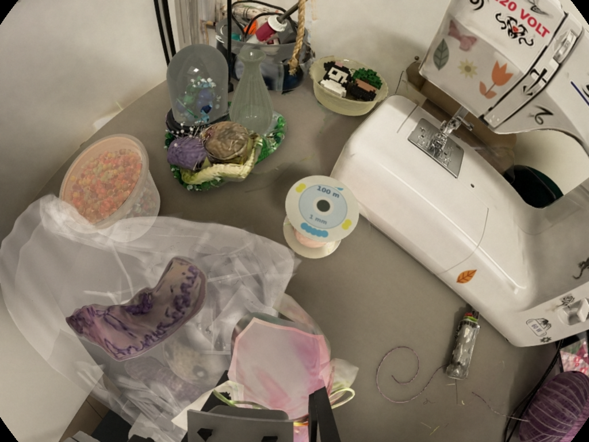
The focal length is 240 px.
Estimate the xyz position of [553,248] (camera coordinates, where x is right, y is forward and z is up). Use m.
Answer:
(0.296, 0.164, -0.032)

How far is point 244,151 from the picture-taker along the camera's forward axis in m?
0.255

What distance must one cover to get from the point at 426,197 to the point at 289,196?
130mm

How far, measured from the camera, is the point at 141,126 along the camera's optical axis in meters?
0.301

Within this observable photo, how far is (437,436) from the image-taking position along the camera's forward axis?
17.4 centimetres

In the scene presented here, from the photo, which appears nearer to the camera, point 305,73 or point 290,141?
point 290,141

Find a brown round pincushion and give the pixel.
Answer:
(229,143)

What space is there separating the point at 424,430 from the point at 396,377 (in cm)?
9.1

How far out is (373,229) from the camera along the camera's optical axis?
275mm

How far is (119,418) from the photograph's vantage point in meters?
0.609

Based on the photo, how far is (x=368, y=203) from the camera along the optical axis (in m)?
0.252

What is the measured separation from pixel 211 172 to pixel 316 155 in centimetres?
13.9

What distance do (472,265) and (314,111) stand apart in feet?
0.979

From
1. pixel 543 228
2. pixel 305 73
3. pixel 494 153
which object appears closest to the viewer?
pixel 543 228

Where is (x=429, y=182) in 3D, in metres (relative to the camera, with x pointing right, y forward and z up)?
(0.133, 0.212, 0.038)

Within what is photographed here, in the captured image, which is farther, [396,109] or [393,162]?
[396,109]

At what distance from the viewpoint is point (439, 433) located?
0.176 metres

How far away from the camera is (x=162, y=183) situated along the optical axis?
26.6 centimetres
